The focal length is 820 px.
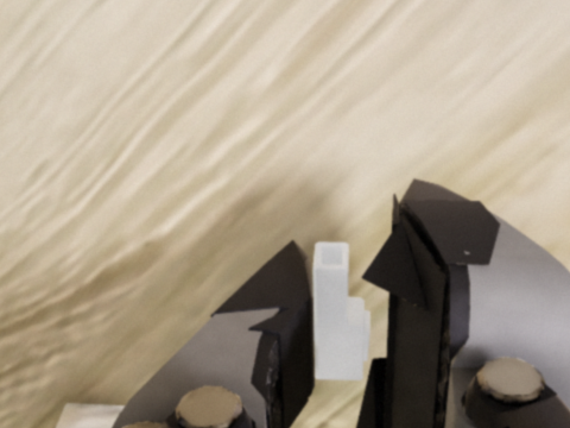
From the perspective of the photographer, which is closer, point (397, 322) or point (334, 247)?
point (397, 322)

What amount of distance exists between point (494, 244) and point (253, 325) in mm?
38

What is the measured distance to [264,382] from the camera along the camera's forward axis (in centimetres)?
11.4

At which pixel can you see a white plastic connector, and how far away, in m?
[340,350], 0.151 m

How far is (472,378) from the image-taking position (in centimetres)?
10.1

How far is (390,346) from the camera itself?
132mm

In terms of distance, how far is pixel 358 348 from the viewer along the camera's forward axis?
0.492 feet

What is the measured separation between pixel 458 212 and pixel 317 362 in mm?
50

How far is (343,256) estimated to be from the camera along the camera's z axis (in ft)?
0.48

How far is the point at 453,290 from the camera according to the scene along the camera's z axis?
0.339ft

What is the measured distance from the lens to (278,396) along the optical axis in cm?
12.8

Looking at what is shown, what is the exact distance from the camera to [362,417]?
15.0 cm

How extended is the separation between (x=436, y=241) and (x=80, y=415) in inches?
4.24

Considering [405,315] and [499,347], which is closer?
[499,347]

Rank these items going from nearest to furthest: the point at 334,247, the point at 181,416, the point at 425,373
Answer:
the point at 181,416 < the point at 425,373 < the point at 334,247

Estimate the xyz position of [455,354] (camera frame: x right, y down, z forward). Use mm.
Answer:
(22, 18, 104)

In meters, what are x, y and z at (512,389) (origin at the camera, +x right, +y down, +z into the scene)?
(0.026, 0.020, 0.092)

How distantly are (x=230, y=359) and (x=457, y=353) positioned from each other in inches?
1.31
